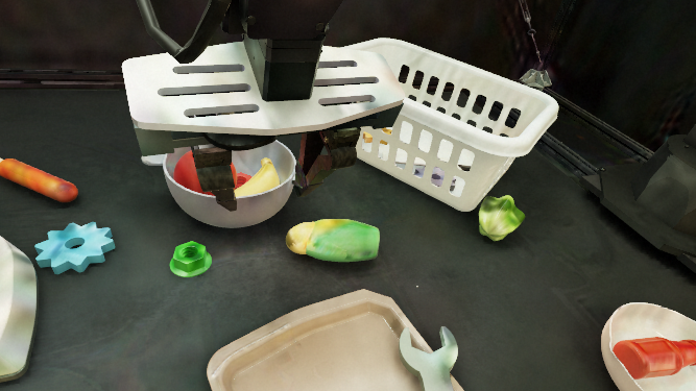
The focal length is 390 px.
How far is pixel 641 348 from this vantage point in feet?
0.948

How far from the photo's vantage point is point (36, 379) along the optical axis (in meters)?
0.255

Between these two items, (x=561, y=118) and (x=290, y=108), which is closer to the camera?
(x=290, y=108)

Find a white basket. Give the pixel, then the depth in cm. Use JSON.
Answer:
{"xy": [415, 130], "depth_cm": 42.9}

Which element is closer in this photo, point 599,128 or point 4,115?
point 4,115

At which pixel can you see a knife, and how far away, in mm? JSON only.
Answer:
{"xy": [19, 168], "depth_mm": 385}

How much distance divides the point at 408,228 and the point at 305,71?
25.5cm

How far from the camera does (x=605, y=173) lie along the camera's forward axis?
0.524 meters

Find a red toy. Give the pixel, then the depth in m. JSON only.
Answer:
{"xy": [644, 364], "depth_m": 0.282}

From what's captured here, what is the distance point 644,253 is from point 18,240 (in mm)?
632

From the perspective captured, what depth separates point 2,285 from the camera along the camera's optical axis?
0.277 meters

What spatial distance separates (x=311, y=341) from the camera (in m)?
0.294

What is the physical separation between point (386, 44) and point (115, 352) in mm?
499

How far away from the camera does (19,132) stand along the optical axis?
1.523 ft

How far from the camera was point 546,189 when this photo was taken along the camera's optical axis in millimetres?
526

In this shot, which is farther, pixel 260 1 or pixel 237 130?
pixel 237 130

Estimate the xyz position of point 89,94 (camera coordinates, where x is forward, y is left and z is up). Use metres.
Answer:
(0.558, 0.351, 0.137)

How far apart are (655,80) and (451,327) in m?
0.597

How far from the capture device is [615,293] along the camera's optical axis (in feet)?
1.251

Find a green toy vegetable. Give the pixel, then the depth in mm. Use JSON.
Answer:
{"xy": [322, 238], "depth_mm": 347}

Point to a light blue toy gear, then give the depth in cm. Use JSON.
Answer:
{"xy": [73, 235], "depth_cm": 34.1}

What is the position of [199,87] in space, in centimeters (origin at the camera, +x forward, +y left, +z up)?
(20.7, 7.5, 5.5)
